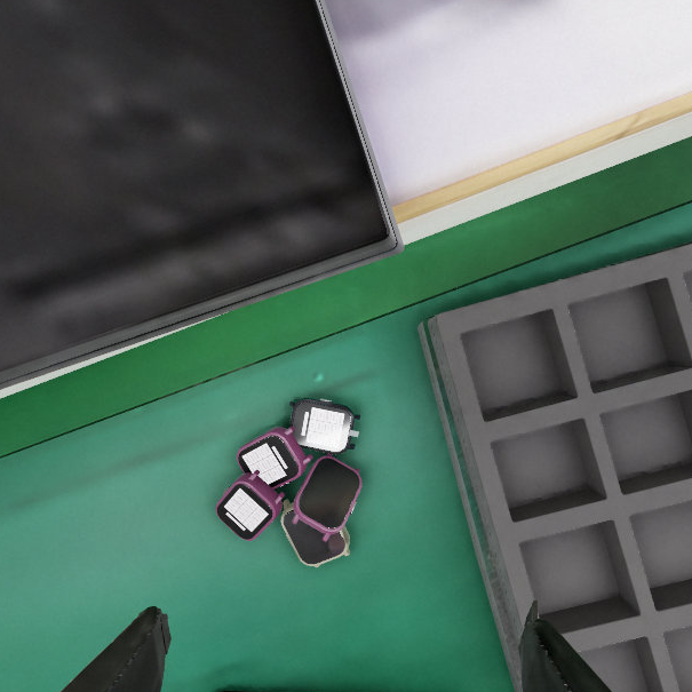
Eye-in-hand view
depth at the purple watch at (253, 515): 320 mm
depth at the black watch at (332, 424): 330 mm
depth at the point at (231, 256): 67 mm
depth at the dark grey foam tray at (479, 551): 311 mm
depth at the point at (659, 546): 279 mm
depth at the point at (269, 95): 67 mm
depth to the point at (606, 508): 260 mm
